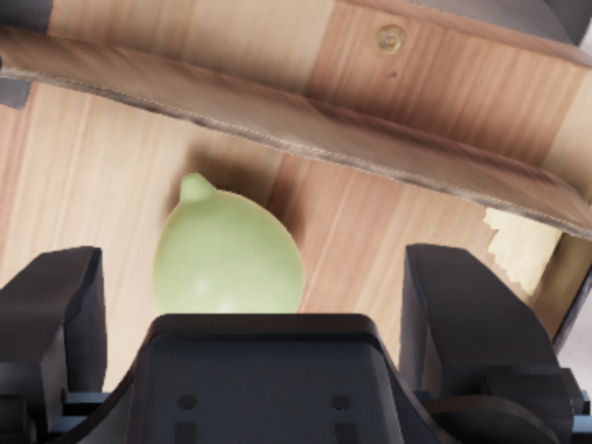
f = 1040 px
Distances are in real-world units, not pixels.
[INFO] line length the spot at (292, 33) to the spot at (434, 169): 0.04 meters.
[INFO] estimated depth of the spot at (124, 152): 0.24 meters.
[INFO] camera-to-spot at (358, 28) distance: 0.23 meters.
